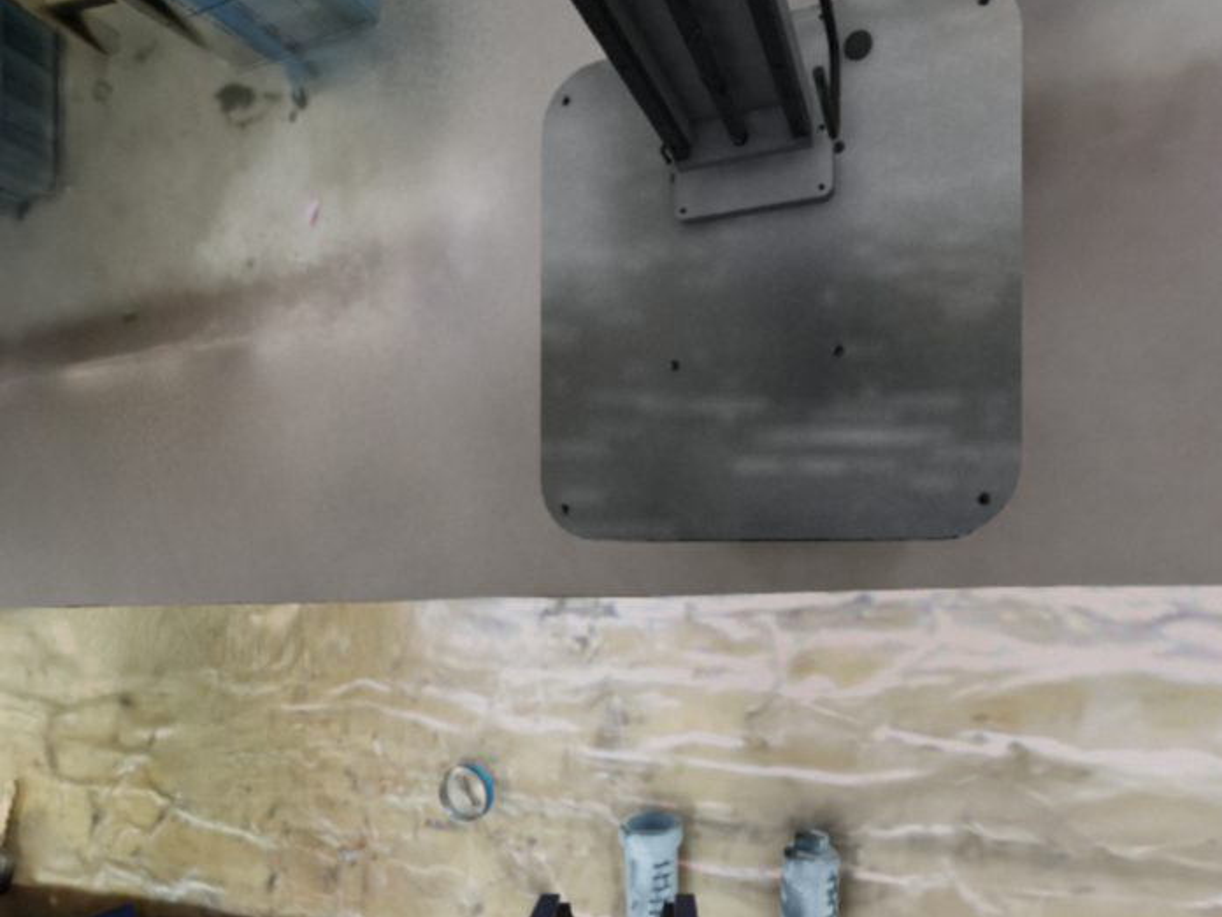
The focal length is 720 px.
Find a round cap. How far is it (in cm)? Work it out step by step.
Pixel: (457, 784)
Opposite edges: (453, 768), (478, 818)
Apparent span = sqrt((478 - 453)**2 + (818 - 768)**2) = 56 px
Actual span ~ 1.7 cm
Depth = focal length * actual span / apparent span = 720 * 1.7 / 56 = 21.9 cm
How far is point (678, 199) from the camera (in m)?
0.773
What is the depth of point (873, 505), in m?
0.717
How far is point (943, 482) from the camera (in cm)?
69.5
